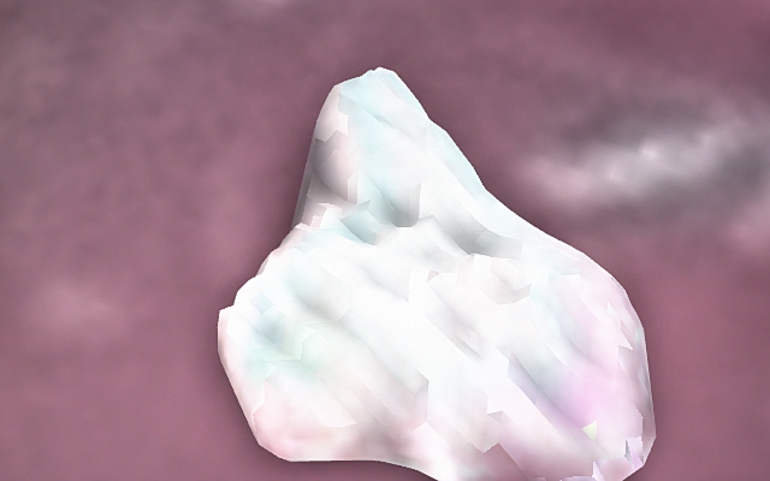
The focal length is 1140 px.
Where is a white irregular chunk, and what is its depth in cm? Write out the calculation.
Position in the image: (443, 368)
Endpoints: (316, 460), (534, 227)
Span in pixels = sqrt((534 - 316)**2 + (460 - 227)**2) = 319 px
Real span ~ 6.4 cm
Depth = focal length * real span / span in pixels = 1140 * 6.4 / 319 = 22.9 cm
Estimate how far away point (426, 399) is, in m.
0.212
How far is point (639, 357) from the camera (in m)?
0.226
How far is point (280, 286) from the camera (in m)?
0.225
